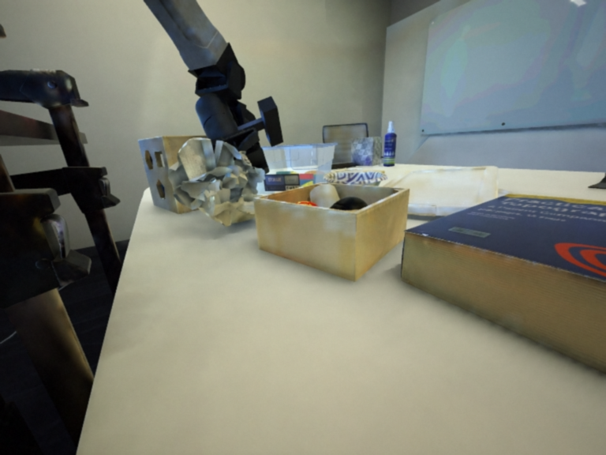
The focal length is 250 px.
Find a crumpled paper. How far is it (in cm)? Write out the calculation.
Position in the image: (226, 178)
Endpoints: (202, 211), (234, 146)
Span in the image = sqrt((234 - 202)^2 + (211 - 146)^2) = 72 px
Actual span: about 10.0 cm
Distance = focal length * actual span / span in the image = 250 * 10.0 / 72 = 34.7 cm
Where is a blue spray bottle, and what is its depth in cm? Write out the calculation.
Position in the image: (390, 145)
Endpoints: (388, 166), (391, 120)
Span in the image = sqrt((391 - 388)^2 + (166 - 120)^2) = 46 px
Actual span: about 19.3 cm
Distance = focal length * actual span / span in the image = 250 * 19.3 / 46 = 104.9 cm
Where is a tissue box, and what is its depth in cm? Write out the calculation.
Position in the image: (360, 148)
Endpoints: (351, 151), (381, 151)
Span in the image = 381 - 351 = 30 px
Actual span: about 15.0 cm
Distance = focal length * actual span / span in the image = 250 * 15.0 / 30 = 125.0 cm
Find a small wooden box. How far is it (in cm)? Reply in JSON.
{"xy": [361, 238], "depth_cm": 21.8}
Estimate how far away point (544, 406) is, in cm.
11.5
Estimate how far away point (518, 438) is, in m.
0.103
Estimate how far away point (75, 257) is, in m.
0.125
